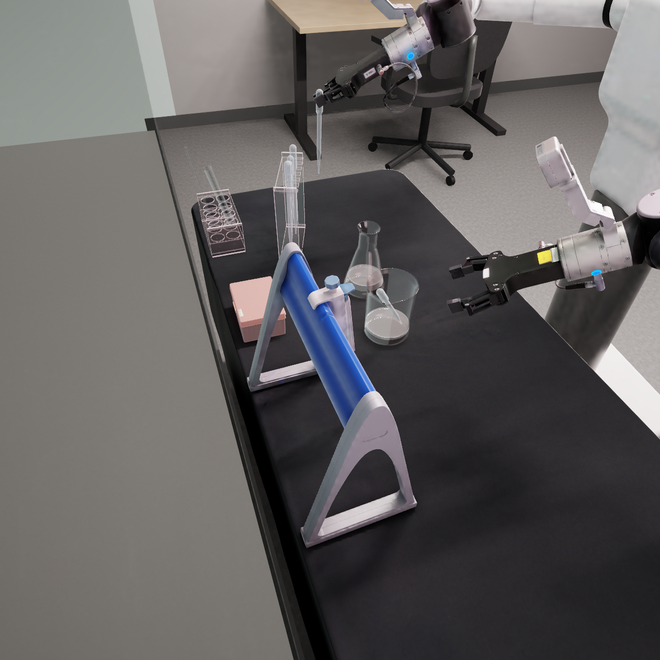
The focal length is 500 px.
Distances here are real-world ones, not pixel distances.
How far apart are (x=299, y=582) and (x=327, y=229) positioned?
2.518 ft

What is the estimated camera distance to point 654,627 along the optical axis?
608mm

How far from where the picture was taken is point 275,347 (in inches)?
36.50

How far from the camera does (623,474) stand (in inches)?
29.71

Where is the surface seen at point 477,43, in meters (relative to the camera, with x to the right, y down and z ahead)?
(0.717, -1.389, 2.415)

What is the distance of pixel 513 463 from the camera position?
2.510 feet

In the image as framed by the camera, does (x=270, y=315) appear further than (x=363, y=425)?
Yes

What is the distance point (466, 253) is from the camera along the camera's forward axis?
1.146 metres

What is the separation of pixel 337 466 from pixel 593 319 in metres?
0.888

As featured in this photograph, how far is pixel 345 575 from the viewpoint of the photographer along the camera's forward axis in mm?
645

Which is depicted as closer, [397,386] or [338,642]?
[338,642]

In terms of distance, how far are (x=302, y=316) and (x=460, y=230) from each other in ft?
6.761

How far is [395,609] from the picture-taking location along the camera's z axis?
61.7 centimetres

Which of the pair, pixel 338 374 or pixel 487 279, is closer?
pixel 338 374

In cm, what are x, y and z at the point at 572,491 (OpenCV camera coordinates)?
(35.8, 23.9, 73.3)

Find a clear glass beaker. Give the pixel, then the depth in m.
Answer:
[385, 332], 0.904 m

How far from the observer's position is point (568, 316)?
1.213 meters

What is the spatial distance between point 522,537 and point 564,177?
0.473 meters
